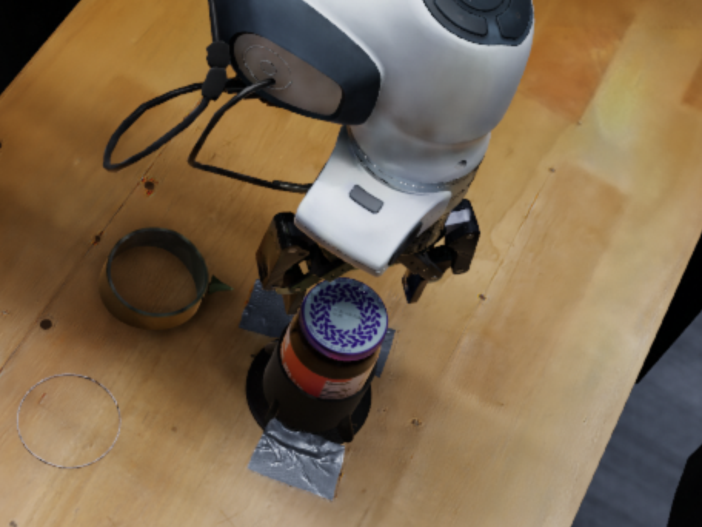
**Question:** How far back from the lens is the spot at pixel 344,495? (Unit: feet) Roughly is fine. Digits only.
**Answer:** 4

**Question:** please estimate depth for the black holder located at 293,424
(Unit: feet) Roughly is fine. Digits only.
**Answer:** 4

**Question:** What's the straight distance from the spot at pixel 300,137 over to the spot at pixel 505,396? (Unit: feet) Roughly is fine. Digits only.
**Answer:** 1

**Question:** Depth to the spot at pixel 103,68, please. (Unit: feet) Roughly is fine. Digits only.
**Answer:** 5

